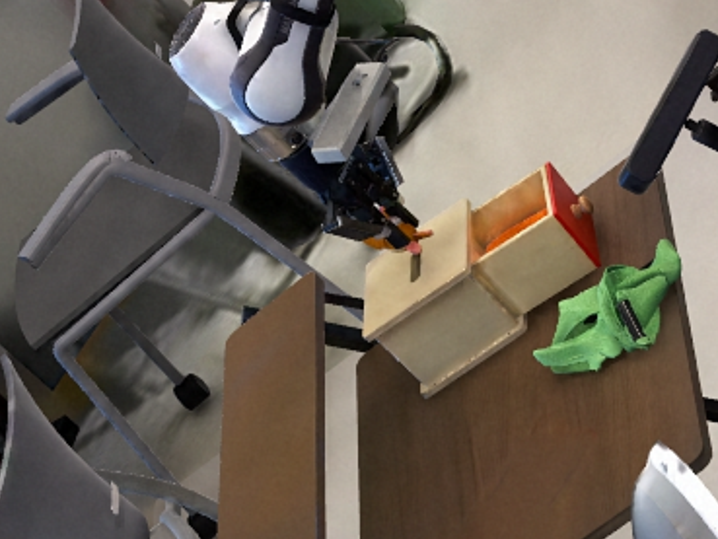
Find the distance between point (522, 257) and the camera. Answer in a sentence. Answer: That's 3.70 m.
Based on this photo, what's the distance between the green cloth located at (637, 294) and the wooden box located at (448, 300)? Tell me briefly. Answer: Straight line: 0.26 m.
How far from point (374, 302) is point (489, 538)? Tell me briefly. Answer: 0.40 m
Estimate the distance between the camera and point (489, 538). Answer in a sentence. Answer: That's 3.48 m.
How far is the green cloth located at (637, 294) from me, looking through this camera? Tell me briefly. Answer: Roughly 3.54 m.
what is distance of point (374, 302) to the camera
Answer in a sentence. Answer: I'd estimate 3.78 m.
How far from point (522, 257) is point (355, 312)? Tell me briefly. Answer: Best guess: 1.79 m.
